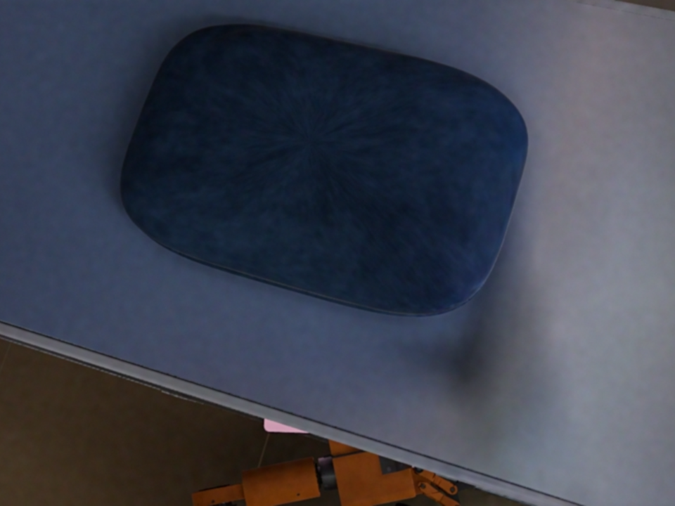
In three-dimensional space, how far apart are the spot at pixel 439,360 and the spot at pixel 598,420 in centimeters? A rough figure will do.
12 cm.
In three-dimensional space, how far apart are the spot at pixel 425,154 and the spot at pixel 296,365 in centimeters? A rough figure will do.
18 cm.
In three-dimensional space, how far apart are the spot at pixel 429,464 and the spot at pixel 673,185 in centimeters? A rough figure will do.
27 cm.
